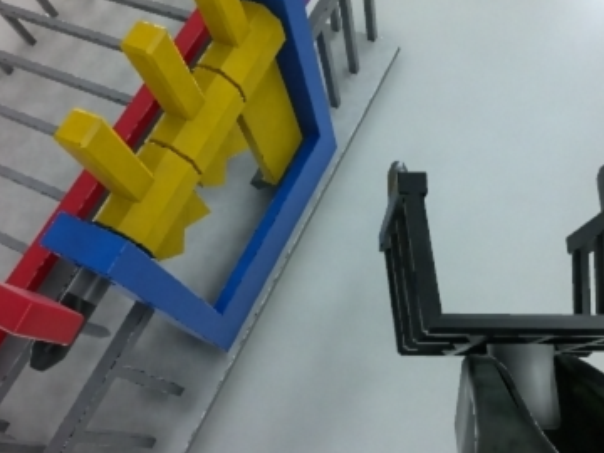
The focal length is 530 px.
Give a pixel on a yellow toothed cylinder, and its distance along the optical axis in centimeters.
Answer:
(146, 198), 14.2 centimeters

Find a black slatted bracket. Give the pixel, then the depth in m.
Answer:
(403, 252), 0.113 m

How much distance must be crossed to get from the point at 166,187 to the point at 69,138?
30 millimetres

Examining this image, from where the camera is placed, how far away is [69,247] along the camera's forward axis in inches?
5.24

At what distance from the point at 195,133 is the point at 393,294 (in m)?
0.070

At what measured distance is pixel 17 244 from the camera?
17.6 cm

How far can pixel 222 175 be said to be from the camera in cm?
17.6

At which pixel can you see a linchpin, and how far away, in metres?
(2, 302), 0.117 metres

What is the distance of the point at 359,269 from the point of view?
22.2cm

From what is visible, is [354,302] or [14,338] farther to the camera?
[354,302]

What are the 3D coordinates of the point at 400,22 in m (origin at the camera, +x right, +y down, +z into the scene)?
(0.051, -0.105, 0.275)

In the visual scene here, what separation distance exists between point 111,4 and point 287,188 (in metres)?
0.176

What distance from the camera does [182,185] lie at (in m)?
0.147

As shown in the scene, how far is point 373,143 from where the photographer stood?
0.247 meters

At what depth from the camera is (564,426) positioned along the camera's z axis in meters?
0.102

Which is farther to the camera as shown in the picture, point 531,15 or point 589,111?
point 531,15

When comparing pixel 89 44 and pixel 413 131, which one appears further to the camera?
pixel 89 44

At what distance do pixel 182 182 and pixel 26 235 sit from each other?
14.1 cm

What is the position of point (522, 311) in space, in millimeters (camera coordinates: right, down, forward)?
(88, 34, 201)

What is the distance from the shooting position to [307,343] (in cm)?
21.3
